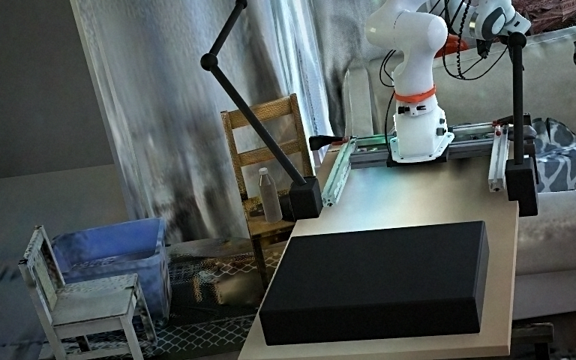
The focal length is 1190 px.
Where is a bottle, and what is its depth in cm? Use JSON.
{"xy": [271, 212], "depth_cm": 425.9}
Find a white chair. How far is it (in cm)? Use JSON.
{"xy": [97, 309], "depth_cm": 399.5}
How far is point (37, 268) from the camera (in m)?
3.988
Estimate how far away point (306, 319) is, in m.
2.619
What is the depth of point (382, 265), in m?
2.719
